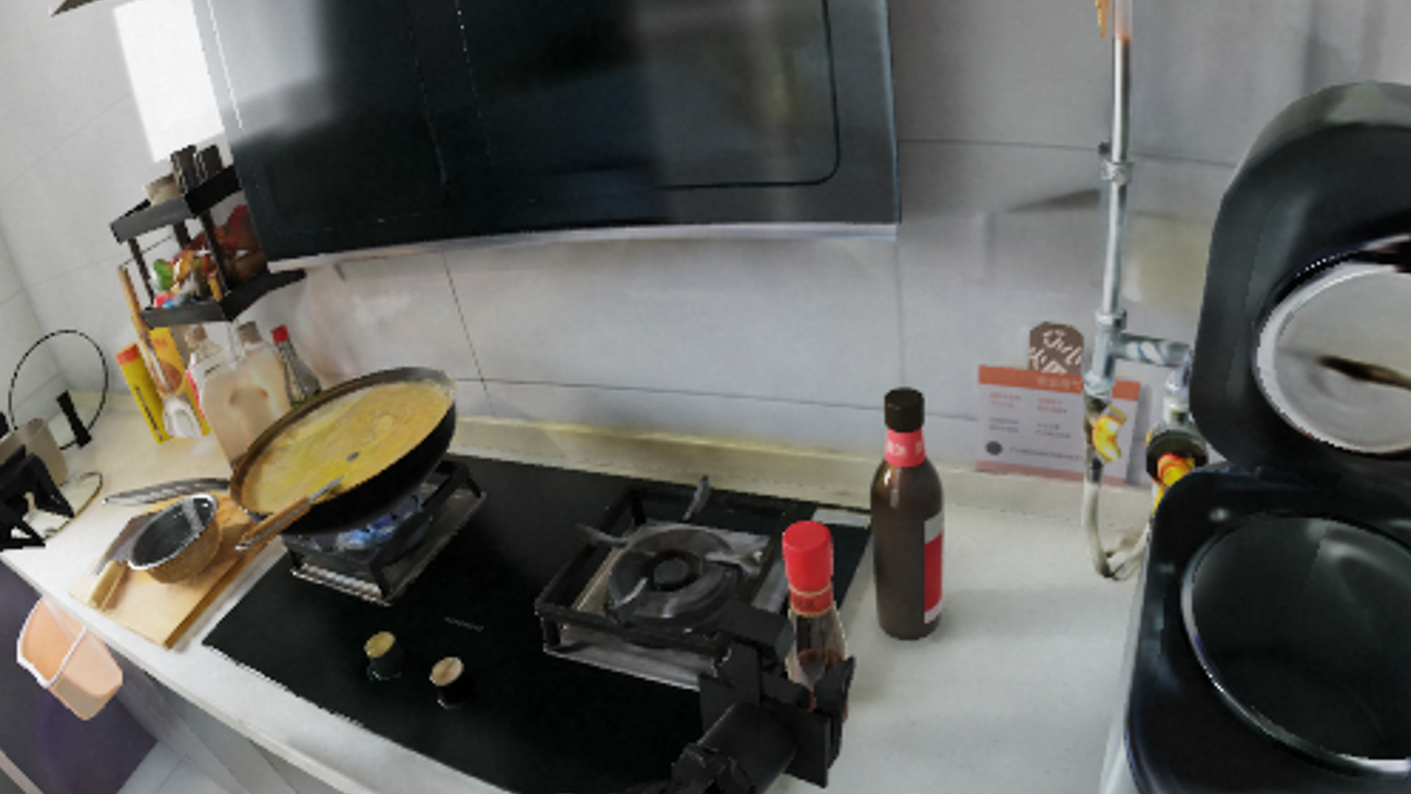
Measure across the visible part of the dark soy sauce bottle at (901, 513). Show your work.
True size ≈ 6.2 cm
Endpoints: (870, 513), (943, 513)
Size in the image = 943 - 870 = 73 px
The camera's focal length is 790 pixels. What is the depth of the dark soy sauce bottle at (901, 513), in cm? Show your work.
Distance from the camera = focal length · true size / size in the image = 790 · 6.2 / 73 = 67.1 cm
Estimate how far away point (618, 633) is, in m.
0.706
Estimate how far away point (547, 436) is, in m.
1.048
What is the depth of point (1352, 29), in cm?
46.3
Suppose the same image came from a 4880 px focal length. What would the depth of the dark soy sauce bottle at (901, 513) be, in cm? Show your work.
Distance from the camera = focal length · true size / size in the image = 4880 · 6.2 / 73 = 414.5 cm
